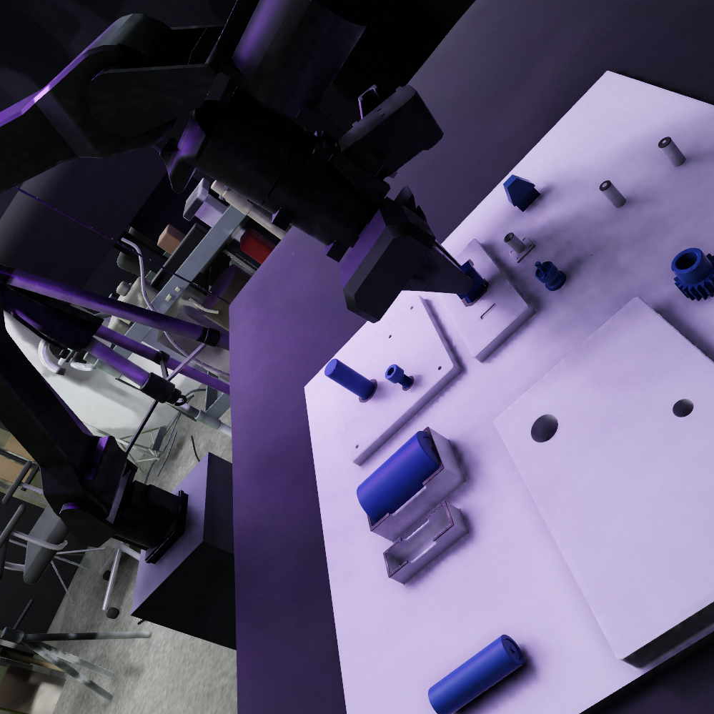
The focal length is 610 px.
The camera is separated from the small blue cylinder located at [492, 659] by 28.1 centimetres.
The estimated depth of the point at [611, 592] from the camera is 25.5 centimetres.
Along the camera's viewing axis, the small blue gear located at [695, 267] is 30.0 centimetres out.
